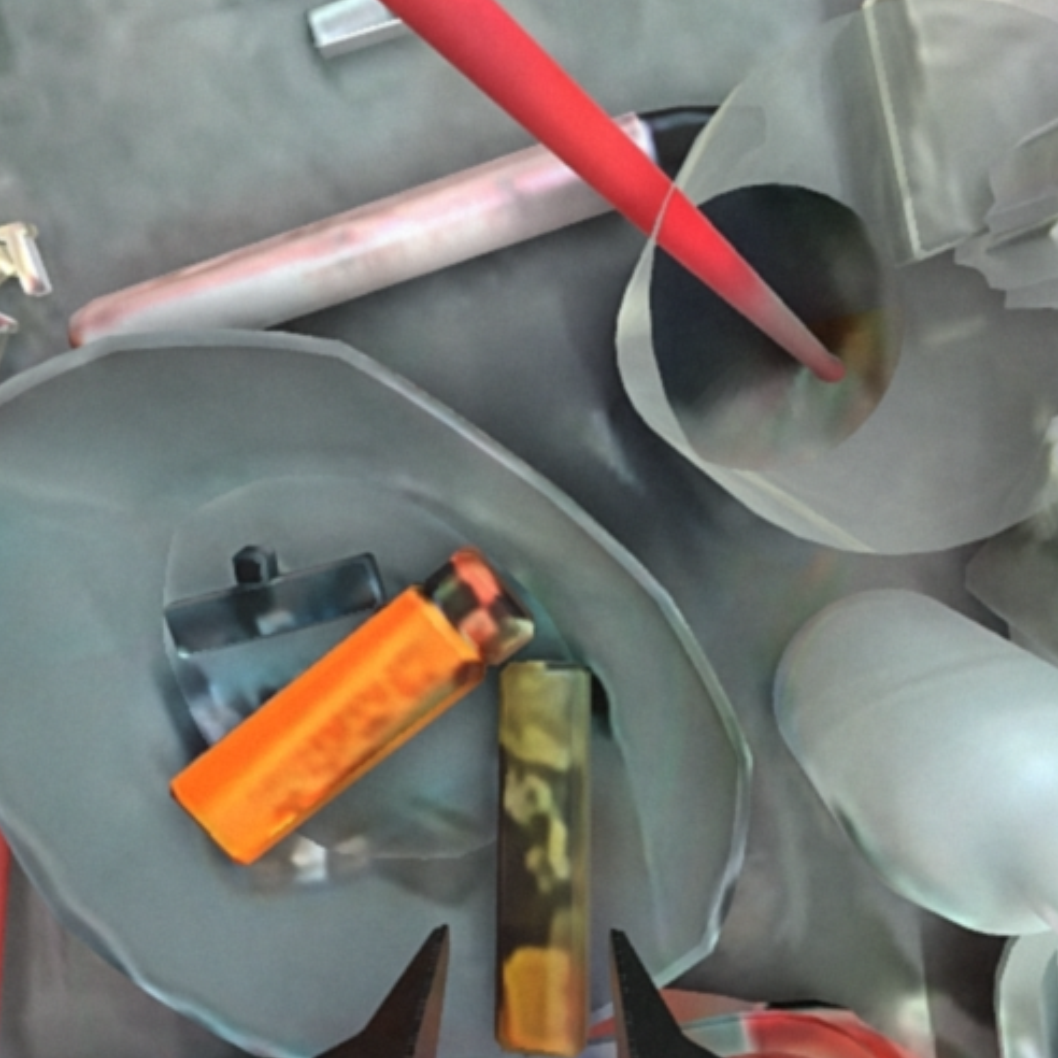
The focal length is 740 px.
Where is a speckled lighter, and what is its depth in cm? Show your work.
Pixel: (527, 904)
Opposite edges: (542, 662), (542, 1055)
Size in the image = 1055 - 662 = 393 px
True size ≈ 7.4 cm
Distance from the camera = focal length · true size / size in the image = 740 · 7.4 / 393 = 13.9 cm
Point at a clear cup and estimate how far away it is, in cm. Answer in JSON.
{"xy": [973, 175], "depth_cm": 10.1}
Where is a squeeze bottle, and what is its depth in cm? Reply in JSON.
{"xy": [880, 680], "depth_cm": 12.7}
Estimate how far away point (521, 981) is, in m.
0.145
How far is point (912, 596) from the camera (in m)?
0.155
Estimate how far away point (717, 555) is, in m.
0.162
